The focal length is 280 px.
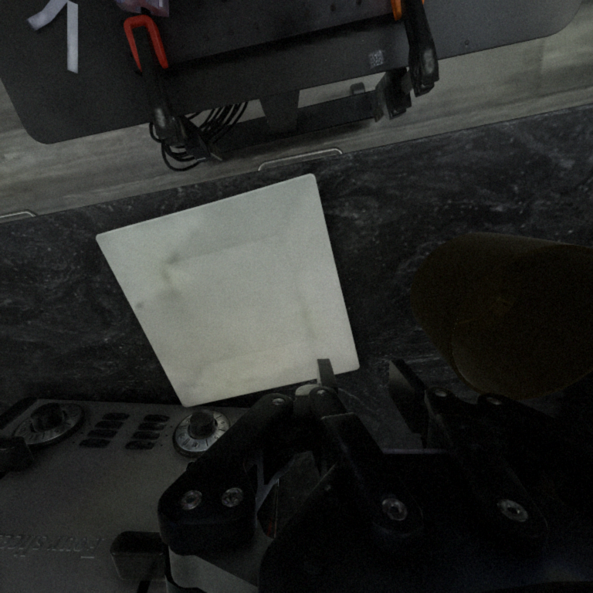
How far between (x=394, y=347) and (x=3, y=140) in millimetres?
1460

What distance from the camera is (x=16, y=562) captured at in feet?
0.55

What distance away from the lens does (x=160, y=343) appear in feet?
0.86

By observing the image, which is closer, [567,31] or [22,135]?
[567,31]

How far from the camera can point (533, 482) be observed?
98 mm

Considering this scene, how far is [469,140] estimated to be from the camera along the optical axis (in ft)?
0.71

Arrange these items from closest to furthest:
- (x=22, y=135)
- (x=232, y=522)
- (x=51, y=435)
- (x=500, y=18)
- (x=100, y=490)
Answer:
1. (x=232, y=522)
2. (x=100, y=490)
3. (x=51, y=435)
4. (x=500, y=18)
5. (x=22, y=135)

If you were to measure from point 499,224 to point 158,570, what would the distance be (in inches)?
13.41

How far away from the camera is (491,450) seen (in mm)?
78

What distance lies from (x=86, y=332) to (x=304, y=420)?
0.27m

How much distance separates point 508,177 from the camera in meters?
0.23

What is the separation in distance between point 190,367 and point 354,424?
0.745 feet

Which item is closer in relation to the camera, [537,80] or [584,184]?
[584,184]

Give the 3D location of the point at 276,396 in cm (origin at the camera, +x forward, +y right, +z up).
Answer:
(11.5, -0.8, -4.1)

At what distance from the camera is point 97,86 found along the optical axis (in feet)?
0.99

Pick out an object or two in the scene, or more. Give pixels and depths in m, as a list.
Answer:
- white square plate (272, 286): 0.252 m

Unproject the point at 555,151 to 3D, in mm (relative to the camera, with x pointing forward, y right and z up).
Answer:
(219, 202, 113)

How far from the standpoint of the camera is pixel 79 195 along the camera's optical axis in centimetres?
105.1
